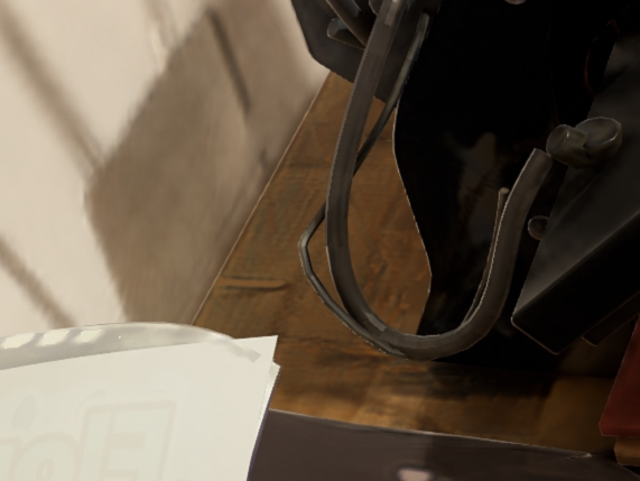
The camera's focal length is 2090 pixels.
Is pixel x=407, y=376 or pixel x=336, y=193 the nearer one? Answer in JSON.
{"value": "pixel x=336, y=193"}
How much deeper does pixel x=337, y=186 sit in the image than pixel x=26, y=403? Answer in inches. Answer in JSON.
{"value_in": 5.9}
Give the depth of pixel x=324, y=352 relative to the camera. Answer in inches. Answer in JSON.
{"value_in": 43.6}
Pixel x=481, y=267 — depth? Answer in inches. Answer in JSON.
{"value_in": 39.9}
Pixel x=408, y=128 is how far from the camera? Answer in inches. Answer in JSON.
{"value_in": 38.2}
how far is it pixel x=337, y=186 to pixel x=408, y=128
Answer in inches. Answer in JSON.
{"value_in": 2.9}
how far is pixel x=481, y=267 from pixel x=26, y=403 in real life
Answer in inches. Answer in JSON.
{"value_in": 12.4}
